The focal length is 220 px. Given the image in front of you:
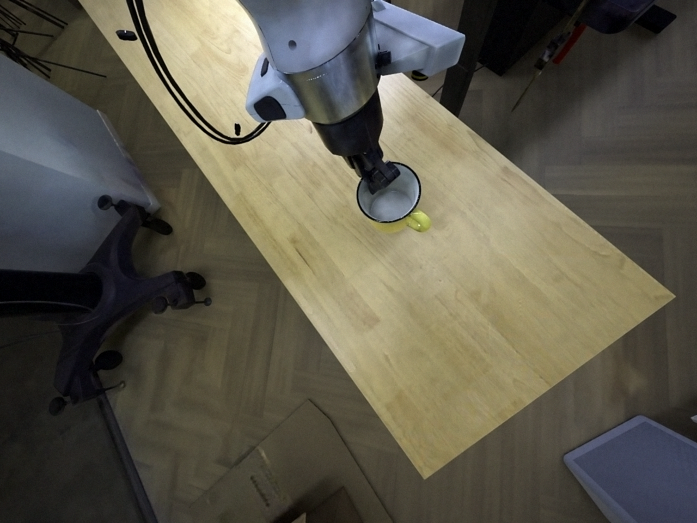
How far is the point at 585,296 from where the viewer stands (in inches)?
14.69

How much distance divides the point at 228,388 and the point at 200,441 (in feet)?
1.079

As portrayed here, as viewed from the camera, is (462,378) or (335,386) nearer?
(462,378)

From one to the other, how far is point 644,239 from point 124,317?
8.294 feet

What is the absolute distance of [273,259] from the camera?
50.4cm

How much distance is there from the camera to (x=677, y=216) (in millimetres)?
914

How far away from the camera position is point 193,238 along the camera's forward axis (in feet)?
4.619

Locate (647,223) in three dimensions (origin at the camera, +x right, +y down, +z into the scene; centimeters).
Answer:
(126.9, -16.3, 93.2)

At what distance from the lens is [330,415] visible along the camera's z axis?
43.28 inches

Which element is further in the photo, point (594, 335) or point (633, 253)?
point (633, 253)

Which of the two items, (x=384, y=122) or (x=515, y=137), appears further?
(x=515, y=137)

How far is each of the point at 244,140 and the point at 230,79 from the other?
0.497m

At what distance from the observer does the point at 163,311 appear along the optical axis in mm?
1039

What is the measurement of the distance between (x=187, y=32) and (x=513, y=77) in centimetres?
142.8

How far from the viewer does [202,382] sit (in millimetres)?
1267

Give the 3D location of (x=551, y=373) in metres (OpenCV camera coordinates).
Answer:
(0.342, 0.188, 0.370)

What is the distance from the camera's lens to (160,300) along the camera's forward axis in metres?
1.042
